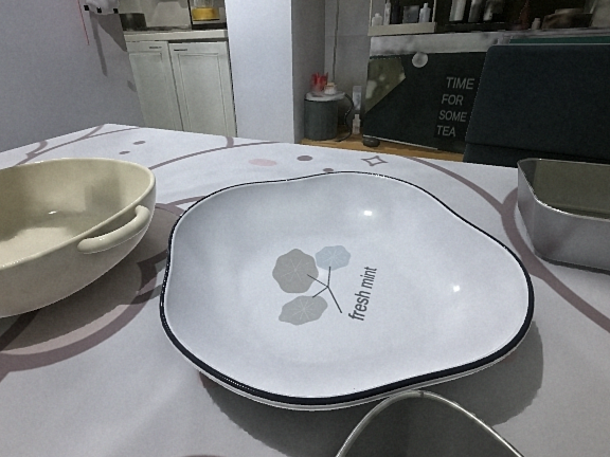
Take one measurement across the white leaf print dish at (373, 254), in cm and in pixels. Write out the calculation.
Actual span ≈ 18.2 cm
Opposite edges: (158, 312), (525, 265)
Span in the image = √((525 - 158)² + (312 - 265)²) = 370 px
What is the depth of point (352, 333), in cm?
17.4
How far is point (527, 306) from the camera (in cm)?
14.0
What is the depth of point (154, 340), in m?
0.180
